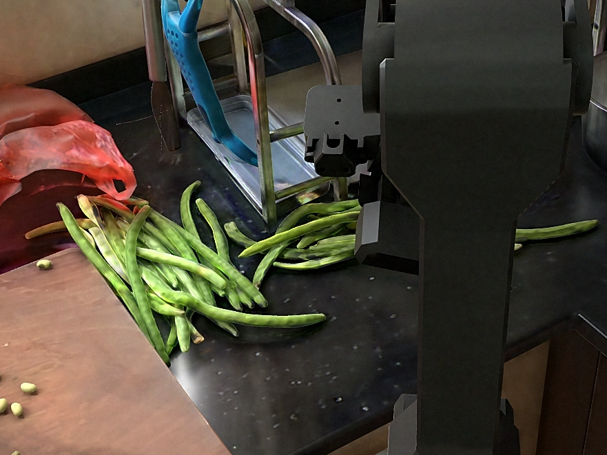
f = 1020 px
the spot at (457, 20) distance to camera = 0.363 metres
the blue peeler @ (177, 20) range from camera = 0.834 metres
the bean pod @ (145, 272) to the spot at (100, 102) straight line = 0.331 metres
